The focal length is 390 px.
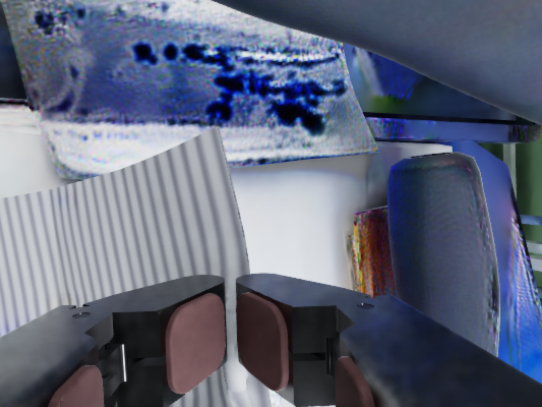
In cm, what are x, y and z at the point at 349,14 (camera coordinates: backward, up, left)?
(-37.5, 17.9, -7.4)

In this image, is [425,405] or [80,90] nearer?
[425,405]

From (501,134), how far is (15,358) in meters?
0.718

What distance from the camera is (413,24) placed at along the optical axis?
388 mm

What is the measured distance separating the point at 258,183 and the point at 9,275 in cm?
27.6

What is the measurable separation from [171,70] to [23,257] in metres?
0.244

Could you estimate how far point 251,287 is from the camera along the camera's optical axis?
0.147 metres

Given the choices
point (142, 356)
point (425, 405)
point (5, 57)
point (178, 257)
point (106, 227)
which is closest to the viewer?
point (425, 405)

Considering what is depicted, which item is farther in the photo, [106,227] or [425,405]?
[106,227]

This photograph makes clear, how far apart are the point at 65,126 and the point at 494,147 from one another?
1.804 m

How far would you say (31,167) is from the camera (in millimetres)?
387

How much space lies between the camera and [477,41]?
404 millimetres

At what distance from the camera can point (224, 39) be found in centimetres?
44.3

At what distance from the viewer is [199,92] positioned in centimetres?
44.7

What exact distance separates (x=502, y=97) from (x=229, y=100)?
326 millimetres

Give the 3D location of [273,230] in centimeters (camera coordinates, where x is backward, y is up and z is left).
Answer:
(-49.5, -3.4, -0.2)

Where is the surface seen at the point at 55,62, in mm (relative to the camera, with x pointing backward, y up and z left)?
(-391, 144, 221)

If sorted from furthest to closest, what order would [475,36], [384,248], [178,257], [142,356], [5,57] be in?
1. [384,248]
2. [5,57]
3. [475,36]
4. [178,257]
5. [142,356]

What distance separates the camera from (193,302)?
0.443ft

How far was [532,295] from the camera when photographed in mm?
652

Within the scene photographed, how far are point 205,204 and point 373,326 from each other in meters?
0.119

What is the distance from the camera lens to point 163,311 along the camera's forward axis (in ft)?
0.407

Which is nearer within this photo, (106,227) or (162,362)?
(162,362)
